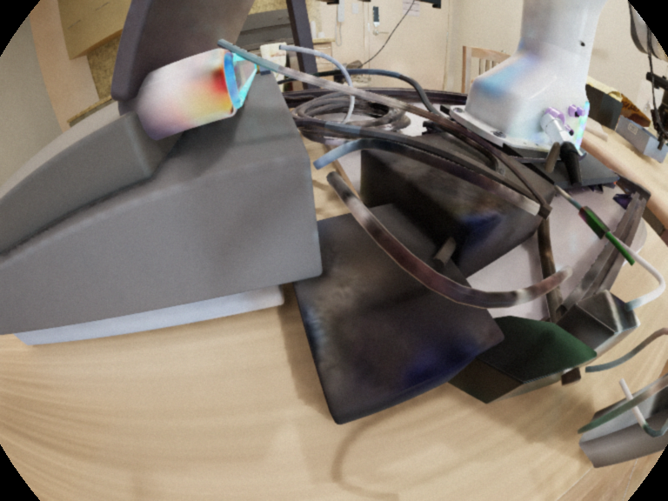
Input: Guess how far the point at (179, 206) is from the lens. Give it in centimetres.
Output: 8.2cm
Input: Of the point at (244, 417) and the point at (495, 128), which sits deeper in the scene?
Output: The point at (495, 128)
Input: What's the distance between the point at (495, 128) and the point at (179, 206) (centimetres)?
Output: 33.3cm
